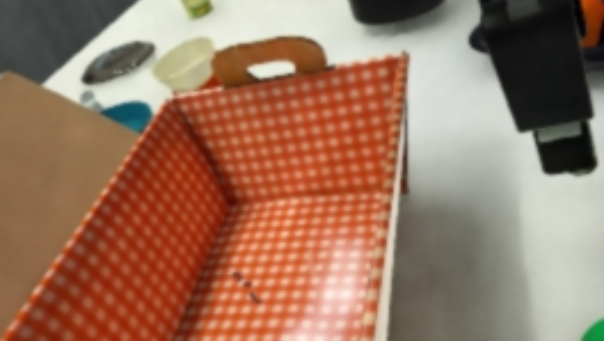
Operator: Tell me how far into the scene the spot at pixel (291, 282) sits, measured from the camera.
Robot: The camera is 35.5 cm from the spot at pixel (291, 282).
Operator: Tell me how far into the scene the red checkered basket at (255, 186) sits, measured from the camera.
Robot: The camera is 42.4 cm from the red checkered basket at (255, 186).
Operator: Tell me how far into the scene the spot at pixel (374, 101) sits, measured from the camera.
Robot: The camera is 37.3 cm from the spot at pixel (374, 101).
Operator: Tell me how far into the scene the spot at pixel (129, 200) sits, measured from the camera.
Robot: The camera is 34.6 cm from the spot at pixel (129, 200).
